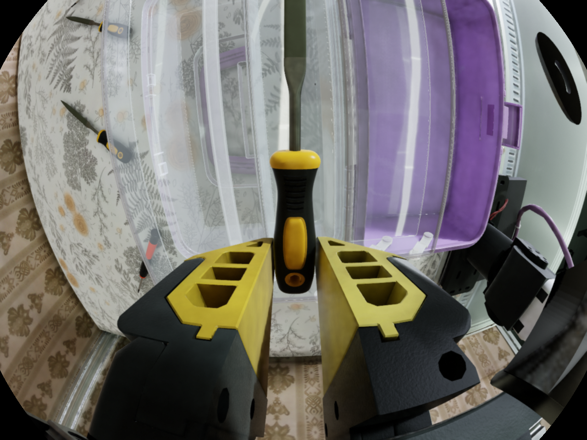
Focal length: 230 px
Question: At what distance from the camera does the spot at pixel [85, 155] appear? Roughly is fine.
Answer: 21 cm

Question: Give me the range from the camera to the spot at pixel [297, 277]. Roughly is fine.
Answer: 9 cm

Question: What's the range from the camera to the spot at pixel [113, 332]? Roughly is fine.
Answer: 37 cm

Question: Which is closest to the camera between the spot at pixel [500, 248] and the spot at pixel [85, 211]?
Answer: the spot at pixel [500, 248]

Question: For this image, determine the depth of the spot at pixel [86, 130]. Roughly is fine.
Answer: 19 cm

